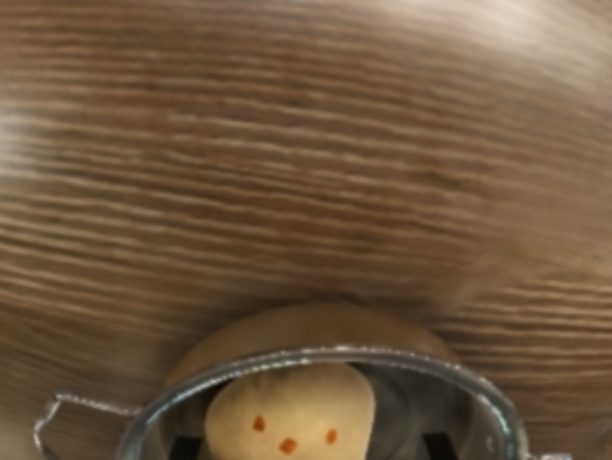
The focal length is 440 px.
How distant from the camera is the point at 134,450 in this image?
0.080 metres

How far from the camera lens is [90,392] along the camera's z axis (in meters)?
0.111

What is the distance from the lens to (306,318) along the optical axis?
0.090 metres

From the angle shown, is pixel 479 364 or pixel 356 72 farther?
pixel 479 364

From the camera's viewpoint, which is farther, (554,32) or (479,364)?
(479,364)

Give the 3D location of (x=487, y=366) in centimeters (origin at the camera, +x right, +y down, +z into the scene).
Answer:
(5.1, 3.9, 11.1)

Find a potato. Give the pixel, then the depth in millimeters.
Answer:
[266,454], 80 millimeters

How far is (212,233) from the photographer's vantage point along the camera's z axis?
97mm

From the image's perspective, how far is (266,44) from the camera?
84 mm

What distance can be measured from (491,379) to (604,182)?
0.063 metres

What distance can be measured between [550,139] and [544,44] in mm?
22

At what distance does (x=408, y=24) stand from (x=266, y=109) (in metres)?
0.036

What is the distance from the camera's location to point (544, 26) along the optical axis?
0.274 ft

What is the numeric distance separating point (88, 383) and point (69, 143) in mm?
68

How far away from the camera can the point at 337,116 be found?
0.089m

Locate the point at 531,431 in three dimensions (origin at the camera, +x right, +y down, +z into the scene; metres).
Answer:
(0.075, 0.067, 0.122)

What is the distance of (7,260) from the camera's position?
3.83 inches
